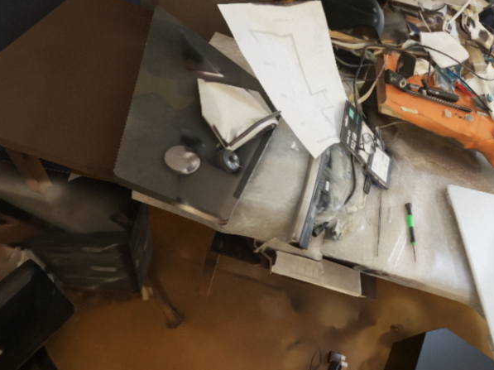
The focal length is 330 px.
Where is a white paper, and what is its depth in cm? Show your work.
Position in the image: (285, 64)
Opposite edges: (268, 2), (340, 142)
Apparent span = sqrt((340 - 268)^2 + (142 - 2)^2) = 157 px
True span: about 30.9 cm
Depth = focal length * true span / apparent span = 330 * 30.9 / 157 = 64.9 cm
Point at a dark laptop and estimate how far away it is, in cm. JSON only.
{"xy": [161, 111], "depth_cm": 56.9}
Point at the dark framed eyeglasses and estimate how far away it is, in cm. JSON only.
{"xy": [381, 146], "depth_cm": 75.5}
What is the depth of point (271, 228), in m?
0.576
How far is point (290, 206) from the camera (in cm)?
57.7
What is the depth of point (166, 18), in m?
0.695
